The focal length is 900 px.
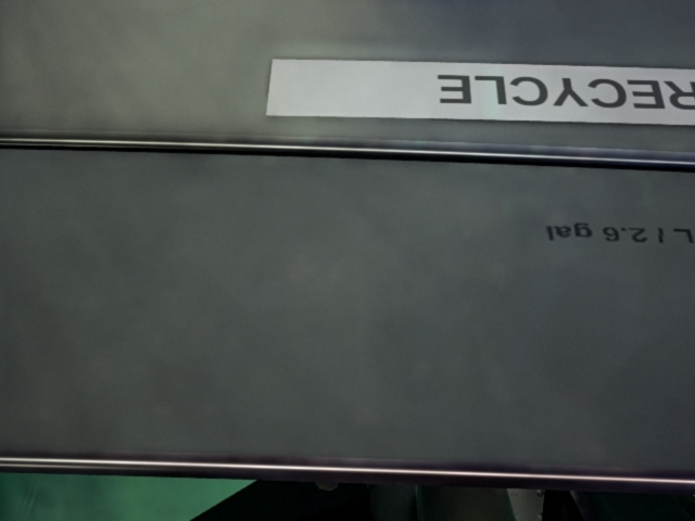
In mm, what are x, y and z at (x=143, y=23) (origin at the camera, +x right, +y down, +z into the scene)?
(-31, -36, 139)

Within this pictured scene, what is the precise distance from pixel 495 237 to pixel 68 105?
6.3cm

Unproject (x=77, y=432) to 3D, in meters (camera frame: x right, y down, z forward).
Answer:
(-0.029, 0.019, 0.098)

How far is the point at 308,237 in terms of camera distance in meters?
0.114

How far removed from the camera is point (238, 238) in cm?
11.4

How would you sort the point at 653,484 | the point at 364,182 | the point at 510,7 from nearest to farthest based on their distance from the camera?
the point at 653,484, the point at 364,182, the point at 510,7

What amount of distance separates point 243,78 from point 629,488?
3.02 inches

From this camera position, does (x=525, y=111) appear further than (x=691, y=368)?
Yes

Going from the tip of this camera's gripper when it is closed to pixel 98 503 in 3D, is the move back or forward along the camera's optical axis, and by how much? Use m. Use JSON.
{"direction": "forward", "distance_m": 0.044}

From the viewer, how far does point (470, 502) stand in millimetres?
114

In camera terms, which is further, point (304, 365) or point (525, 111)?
point (525, 111)

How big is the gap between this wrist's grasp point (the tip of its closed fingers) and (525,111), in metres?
0.065

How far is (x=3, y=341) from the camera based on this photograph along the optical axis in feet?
0.344

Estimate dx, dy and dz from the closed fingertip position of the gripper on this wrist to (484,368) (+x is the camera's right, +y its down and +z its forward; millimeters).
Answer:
(-9, -17, -66)

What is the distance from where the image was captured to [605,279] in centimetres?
11.2

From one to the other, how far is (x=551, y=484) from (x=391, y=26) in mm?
75

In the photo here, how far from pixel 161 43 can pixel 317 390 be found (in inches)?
2.49

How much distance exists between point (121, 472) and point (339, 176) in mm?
48

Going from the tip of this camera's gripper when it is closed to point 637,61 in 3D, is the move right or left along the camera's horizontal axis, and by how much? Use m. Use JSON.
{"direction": "right", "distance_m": 0.019}

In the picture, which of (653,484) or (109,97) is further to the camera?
(109,97)

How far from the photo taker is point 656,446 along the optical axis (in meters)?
0.098

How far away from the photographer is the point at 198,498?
216 millimetres

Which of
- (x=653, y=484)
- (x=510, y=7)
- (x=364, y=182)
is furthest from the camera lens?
(x=510, y=7)

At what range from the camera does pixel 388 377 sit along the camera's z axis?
0.103 meters

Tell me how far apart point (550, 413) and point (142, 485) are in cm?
14.1

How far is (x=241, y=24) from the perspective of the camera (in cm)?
13.9

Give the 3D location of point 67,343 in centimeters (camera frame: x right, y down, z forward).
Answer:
(-3.2, 1.0, 10.5)
